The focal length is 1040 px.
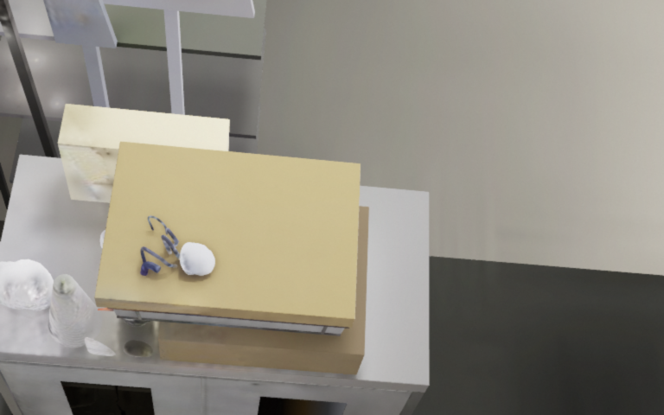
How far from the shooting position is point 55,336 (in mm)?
2088

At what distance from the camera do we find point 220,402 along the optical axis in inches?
90.94

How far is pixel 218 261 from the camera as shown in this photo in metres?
1.922

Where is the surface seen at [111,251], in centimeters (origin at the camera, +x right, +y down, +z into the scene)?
(-40.4, 8.0, 190.9)

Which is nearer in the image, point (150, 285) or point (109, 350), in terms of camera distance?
point (150, 285)

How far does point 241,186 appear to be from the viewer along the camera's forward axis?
200.1 cm

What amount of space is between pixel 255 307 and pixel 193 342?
0.198 meters

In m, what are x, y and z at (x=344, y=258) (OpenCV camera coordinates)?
(0.023, 0.096, 1.952)

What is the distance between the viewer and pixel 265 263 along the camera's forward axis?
6.335ft

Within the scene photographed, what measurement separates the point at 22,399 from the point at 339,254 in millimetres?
885

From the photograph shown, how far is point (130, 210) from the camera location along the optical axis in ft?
6.404

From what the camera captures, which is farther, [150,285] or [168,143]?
[168,143]

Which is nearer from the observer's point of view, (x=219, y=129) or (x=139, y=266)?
(x=139, y=266)

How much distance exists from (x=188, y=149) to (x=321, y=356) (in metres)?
0.481

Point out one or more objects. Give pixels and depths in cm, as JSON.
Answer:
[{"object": "white rounded blob", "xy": [189, 260], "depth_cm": 188.9}, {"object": "small white scrap", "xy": [96, 345], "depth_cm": 204.3}, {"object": "white cone", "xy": [68, 309], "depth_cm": 199.2}]

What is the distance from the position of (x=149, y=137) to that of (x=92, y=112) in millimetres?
127

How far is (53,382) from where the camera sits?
2238 mm

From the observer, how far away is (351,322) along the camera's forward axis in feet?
6.277
